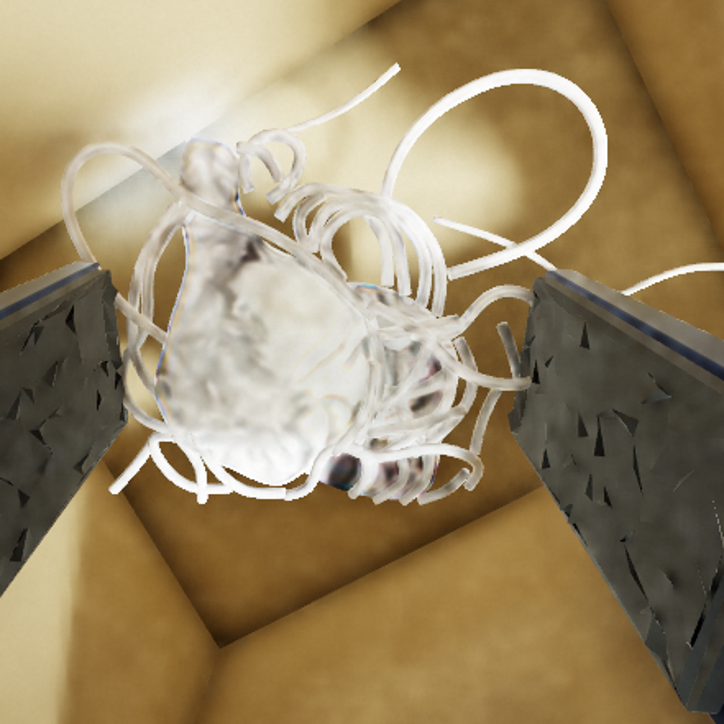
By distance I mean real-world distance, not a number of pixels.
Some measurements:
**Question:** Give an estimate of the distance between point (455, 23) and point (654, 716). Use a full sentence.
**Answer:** The real-world distance between point (455, 23) and point (654, 716) is approximately 12.8 centimeters.

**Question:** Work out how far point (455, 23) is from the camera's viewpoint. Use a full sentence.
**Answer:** The depth of point (455, 23) is 12.6 centimeters.

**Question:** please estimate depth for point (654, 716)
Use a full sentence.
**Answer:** The range from the camera to point (654, 716) is 6.9 centimeters.

